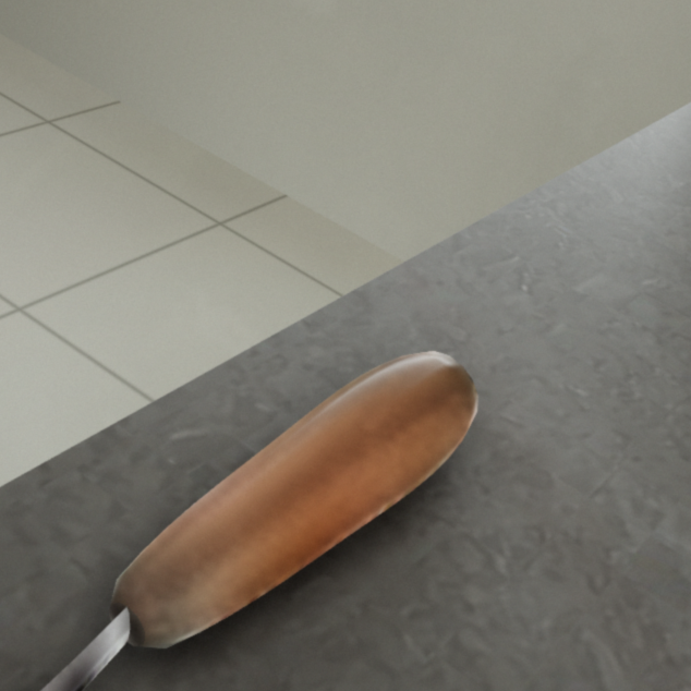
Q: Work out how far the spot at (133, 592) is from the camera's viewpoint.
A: 22.4 centimeters
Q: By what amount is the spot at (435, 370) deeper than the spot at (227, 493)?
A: 4.6 centimeters
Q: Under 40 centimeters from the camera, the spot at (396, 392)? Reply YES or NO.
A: YES
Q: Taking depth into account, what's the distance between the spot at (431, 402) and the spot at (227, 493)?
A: 6.1 centimeters
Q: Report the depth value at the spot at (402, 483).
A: 27.0 centimeters
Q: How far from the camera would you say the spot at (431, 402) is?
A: 28.0 centimeters
